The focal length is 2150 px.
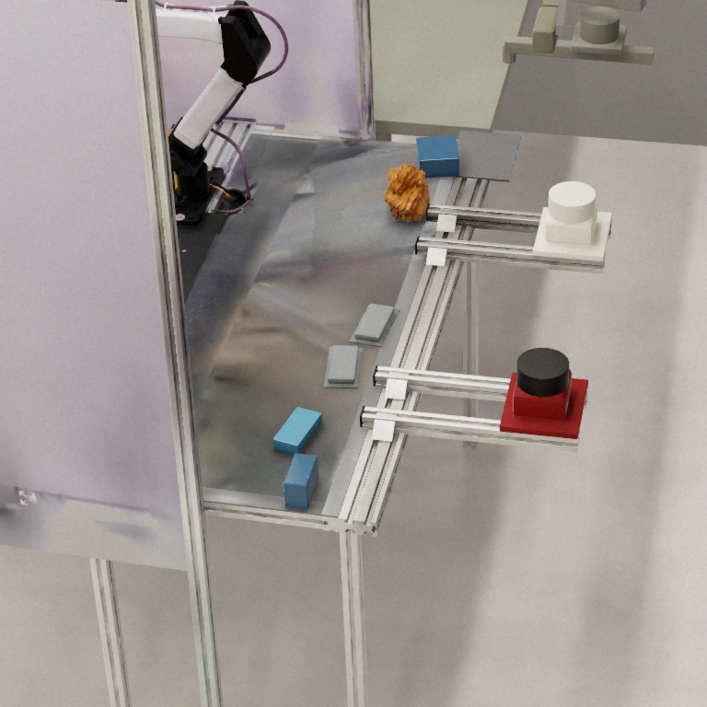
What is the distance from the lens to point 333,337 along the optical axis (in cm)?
386.4

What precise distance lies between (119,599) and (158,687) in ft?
0.894

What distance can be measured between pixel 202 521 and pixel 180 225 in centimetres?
87.0

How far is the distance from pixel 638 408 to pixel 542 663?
0.851 m

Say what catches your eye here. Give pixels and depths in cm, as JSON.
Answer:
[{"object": "blue rectangular block", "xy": [297, 494], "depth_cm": 347.1}, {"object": "beige rectangular block", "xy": [541, 25], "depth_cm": 404.1}, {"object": "gray rectangular block", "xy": [338, 370], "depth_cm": 376.0}]

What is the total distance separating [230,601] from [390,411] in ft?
3.066

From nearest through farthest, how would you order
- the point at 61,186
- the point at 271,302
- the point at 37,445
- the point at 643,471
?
the point at 61,186
the point at 37,445
the point at 271,302
the point at 643,471

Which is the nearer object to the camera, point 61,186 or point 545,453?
point 61,186

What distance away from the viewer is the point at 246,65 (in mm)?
3979

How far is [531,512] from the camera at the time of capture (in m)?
4.619

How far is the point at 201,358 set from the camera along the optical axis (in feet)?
12.554

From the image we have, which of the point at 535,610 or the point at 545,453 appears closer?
the point at 535,610

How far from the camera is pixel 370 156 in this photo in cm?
435.6

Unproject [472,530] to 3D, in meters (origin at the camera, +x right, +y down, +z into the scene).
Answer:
(0.254, 0.378, 4.578)

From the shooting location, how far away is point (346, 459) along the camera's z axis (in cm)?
358.6

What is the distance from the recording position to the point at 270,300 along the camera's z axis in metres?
3.962

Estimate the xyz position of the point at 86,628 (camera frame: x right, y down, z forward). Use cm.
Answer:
(-54.3, 56.0, 437.6)

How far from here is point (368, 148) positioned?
4.379m
